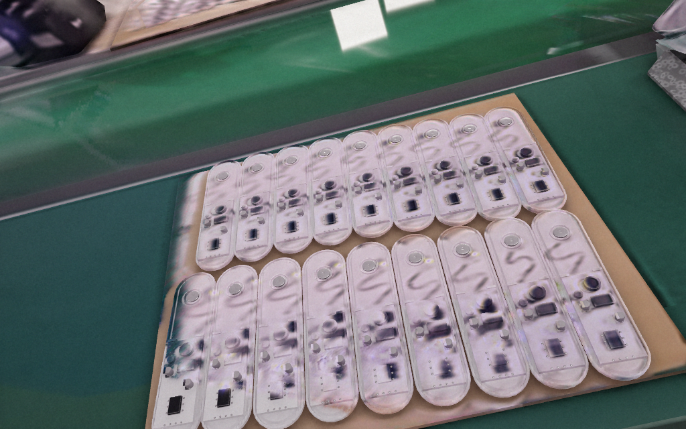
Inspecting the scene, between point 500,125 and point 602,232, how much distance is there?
5.76 inches

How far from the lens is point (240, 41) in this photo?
830mm

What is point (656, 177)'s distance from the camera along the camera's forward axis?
0.440 meters

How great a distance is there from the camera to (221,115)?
26.94 inches

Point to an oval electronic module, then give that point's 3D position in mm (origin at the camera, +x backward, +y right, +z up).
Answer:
[583,281], at (-372, 167, -46)

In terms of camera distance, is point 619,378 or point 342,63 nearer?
point 619,378

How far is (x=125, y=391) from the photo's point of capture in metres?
0.409

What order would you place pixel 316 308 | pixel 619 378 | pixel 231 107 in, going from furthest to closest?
pixel 231 107
pixel 316 308
pixel 619 378

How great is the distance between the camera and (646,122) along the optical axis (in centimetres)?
48.6

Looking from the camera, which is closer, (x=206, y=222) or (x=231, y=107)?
(x=206, y=222)

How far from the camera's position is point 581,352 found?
342mm

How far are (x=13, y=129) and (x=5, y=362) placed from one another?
46.2cm

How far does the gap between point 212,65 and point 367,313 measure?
539 millimetres

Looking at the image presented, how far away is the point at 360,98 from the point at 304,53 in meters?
0.161

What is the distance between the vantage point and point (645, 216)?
1.366 ft

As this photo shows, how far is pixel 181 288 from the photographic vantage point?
1.482ft

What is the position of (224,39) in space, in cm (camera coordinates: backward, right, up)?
(-84.8, -18.8, 27.8)

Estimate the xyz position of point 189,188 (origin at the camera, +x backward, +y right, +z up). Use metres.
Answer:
(-0.555, -0.160, 0.027)
